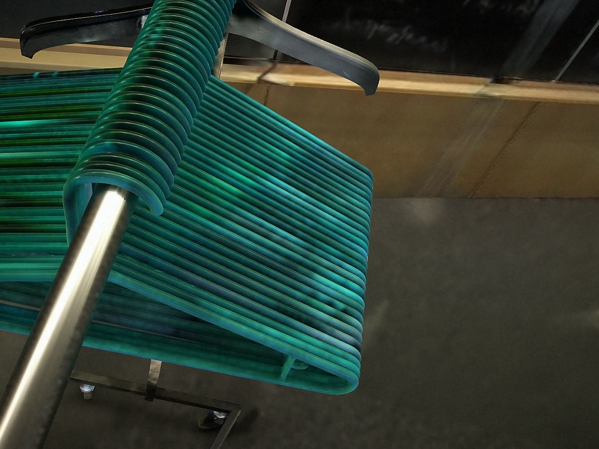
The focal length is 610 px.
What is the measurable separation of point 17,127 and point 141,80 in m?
0.220

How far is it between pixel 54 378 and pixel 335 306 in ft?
0.978

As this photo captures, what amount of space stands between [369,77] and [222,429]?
1.272 meters

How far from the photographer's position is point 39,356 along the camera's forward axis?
0.288 m

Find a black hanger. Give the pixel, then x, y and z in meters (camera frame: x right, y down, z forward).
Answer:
(344, 61), at (0.055, -0.197, 0.742)

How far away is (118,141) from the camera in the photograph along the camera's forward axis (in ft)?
1.200

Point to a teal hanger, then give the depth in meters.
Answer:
[107,346], 0.523 meters

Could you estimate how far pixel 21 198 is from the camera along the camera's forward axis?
1.649 ft

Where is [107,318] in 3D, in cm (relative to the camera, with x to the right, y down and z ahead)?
(-16.8, 8.2, 53.8)

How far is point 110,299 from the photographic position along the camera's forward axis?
0.548 meters

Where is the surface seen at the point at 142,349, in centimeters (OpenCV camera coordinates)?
(-13.5, 10.7, 52.8)

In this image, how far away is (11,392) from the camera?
0.278 meters

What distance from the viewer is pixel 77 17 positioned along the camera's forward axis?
66.6 centimetres

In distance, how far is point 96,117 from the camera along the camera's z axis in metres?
0.554

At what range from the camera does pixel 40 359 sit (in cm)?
28.7

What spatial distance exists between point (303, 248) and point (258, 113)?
5.75 inches

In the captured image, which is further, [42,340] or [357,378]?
[357,378]

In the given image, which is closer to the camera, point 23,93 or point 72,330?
point 72,330

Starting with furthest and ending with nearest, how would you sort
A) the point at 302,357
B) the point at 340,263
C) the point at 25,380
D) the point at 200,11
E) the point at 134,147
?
the point at 340,263 > the point at 302,357 > the point at 200,11 > the point at 134,147 > the point at 25,380

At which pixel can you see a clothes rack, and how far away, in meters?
[78, 280], 0.315 meters
